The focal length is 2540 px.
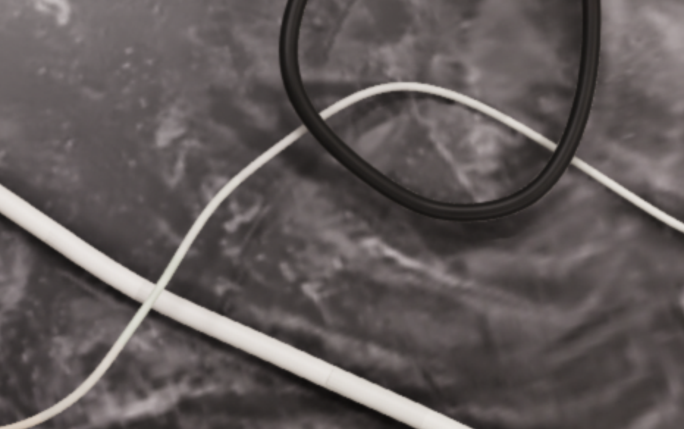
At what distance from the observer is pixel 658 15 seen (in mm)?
882

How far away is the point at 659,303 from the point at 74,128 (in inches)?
8.32

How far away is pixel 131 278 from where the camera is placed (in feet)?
2.85

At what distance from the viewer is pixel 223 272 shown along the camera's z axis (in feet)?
2.88

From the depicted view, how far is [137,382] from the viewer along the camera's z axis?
2.865 feet

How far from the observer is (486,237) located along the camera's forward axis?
0.88m

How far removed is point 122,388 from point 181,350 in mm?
24

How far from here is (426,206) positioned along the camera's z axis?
861mm

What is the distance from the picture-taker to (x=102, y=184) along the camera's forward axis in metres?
0.88

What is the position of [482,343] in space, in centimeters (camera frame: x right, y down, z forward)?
(4.8, 4.4, 87.1)

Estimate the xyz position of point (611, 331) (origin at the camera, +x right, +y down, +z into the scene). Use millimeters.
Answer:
(93, 40, 870)

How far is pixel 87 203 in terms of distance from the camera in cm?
88.0

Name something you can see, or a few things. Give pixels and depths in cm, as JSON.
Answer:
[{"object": "black cord", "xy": [584, 77], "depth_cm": 86.8}]

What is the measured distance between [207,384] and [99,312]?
45 mm

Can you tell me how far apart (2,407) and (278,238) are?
11.1cm
